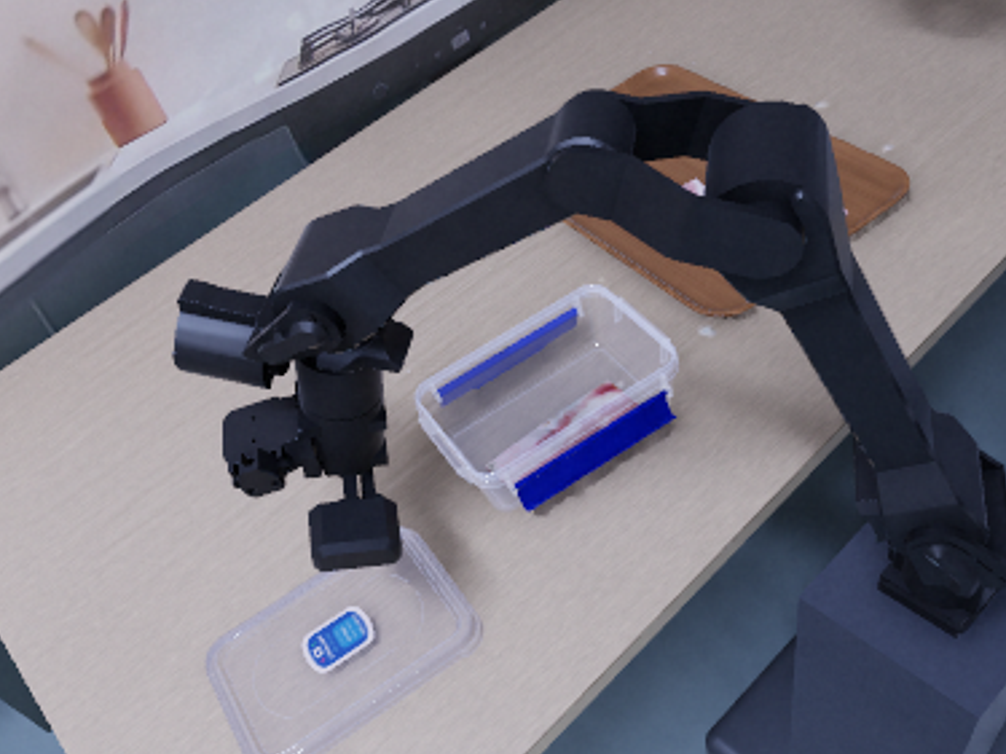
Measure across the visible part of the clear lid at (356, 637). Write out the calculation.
Actual size ≈ 20.4 cm
Opposite edges: (231, 725), (447, 574)
Size in pixels = sqrt((447 - 231)^2 + (725 - 574)^2) = 264 px
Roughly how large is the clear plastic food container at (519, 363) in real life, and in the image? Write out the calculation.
Actual size ≈ 21.3 cm
Opposite edges: (451, 462), (659, 330)
Size in pixels = sqrt((659 - 451)^2 + (462 - 330)^2) = 246 px
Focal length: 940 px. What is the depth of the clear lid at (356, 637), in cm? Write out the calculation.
Depth = focal length * actual size / size in pixels = 940 * 20.4 / 264 = 72.6 cm
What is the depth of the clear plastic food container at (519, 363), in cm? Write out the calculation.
Depth = focal length * actual size / size in pixels = 940 * 21.3 / 246 = 81.4 cm
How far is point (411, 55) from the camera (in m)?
1.25
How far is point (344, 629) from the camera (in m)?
0.76
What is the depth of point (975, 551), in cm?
56.4
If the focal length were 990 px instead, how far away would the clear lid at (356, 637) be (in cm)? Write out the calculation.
Depth = focal length * actual size / size in pixels = 990 * 20.4 / 264 = 76.5 cm
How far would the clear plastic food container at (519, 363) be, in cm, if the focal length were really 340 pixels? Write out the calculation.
Depth = focal length * actual size / size in pixels = 340 * 21.3 / 246 = 29.4 cm
